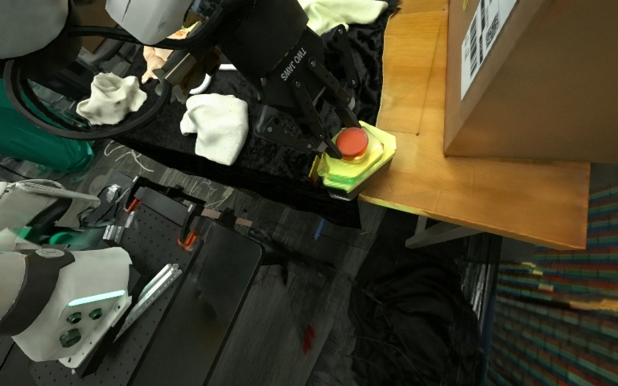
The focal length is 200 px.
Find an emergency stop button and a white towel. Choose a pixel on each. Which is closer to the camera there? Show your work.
Emergency stop button: pixel (355, 171), depth ≈ 26.3 cm
White towel: pixel (212, 110), depth ≈ 44.7 cm
Comparison: 26.3 < 44.7
Closer: emergency stop button
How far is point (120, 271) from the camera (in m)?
0.408
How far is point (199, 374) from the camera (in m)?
0.380
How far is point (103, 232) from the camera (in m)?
0.510
